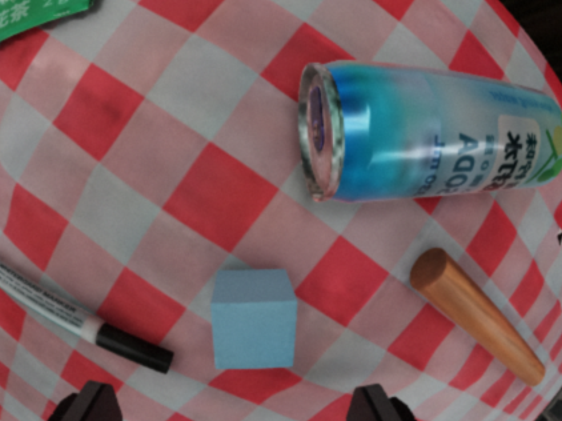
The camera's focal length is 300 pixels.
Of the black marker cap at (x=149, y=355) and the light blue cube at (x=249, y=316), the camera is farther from the black marker cap.
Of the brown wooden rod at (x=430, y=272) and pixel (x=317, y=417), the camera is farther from pixel (x=317, y=417).
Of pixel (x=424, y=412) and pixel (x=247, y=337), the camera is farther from pixel (x=424, y=412).
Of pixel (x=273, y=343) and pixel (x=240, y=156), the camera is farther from pixel (x=240, y=156).
